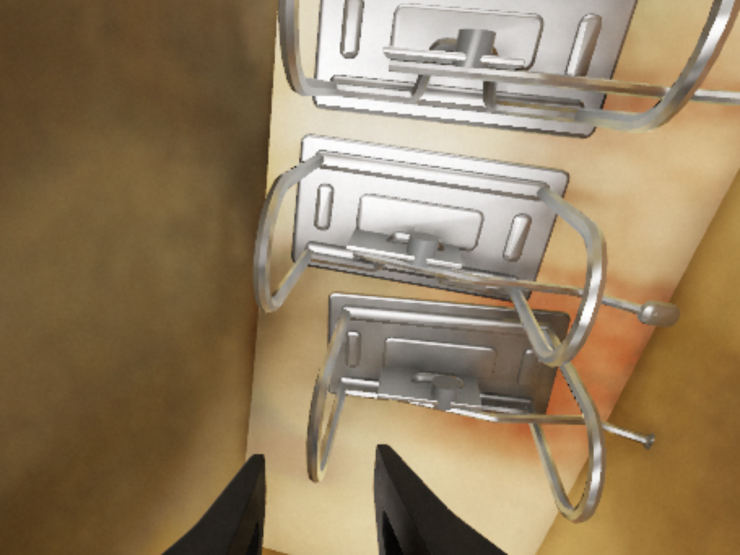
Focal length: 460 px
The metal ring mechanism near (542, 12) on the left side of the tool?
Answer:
no
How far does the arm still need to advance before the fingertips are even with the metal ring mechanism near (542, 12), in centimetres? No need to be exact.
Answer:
5
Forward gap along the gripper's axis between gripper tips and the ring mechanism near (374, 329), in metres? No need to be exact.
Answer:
0.06
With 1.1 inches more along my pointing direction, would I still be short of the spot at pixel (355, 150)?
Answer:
yes
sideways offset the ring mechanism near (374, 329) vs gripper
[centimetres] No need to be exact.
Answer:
2 to the right
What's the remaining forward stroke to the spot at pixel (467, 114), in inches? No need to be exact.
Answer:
2
